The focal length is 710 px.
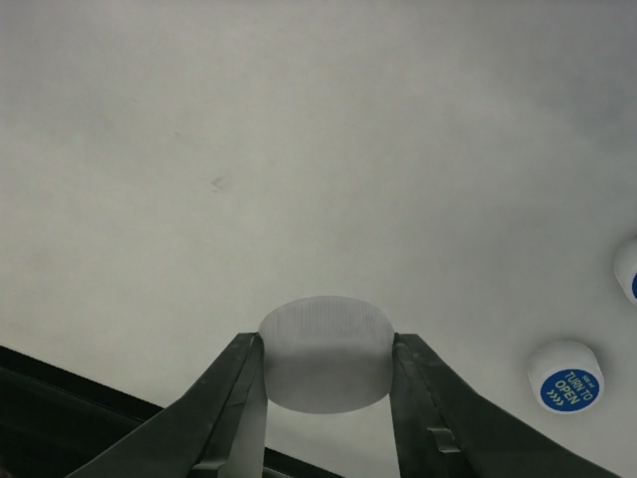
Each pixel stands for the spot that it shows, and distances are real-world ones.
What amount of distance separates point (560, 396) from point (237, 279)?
0.151 m

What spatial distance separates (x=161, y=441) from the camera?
91mm

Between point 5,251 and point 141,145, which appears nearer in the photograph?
point 141,145

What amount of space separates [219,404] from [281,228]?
7.67 inches

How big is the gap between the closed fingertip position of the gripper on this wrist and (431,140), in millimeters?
147

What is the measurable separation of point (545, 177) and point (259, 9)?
126 millimetres

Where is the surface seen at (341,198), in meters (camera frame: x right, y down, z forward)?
(0.009, -0.016, 0.288)

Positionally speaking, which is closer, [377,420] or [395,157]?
[395,157]

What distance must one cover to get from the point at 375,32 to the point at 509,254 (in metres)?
0.108

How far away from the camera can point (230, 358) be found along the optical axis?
0.127 metres

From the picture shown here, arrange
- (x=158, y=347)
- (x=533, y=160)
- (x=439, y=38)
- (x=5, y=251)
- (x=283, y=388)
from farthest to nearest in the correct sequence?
(x=158, y=347), (x=5, y=251), (x=533, y=160), (x=439, y=38), (x=283, y=388)

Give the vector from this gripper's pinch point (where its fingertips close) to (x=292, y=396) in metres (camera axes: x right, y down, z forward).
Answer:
(-0.007, 0.014, 0.001)

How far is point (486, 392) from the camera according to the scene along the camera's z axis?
336mm

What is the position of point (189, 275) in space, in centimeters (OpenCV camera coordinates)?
(-5.6, 1.6, 31.3)

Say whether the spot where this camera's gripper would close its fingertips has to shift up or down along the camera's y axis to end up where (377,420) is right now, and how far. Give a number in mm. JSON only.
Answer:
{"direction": "down", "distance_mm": 71}

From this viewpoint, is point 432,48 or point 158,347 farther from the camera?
point 158,347

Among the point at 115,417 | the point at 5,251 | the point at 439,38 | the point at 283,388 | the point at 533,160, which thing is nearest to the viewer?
the point at 283,388

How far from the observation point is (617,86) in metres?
0.257

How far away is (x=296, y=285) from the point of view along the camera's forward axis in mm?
312

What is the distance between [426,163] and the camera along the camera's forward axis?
278 millimetres

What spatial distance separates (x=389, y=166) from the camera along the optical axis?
279 millimetres

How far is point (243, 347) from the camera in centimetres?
13.4

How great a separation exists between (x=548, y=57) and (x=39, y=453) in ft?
0.966

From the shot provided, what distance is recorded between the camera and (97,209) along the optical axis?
299 millimetres

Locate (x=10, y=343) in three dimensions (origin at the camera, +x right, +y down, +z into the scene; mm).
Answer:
(-147, 50, 341)

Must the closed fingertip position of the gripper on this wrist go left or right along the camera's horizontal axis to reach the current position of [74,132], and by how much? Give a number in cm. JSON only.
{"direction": "left", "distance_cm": 9.8}
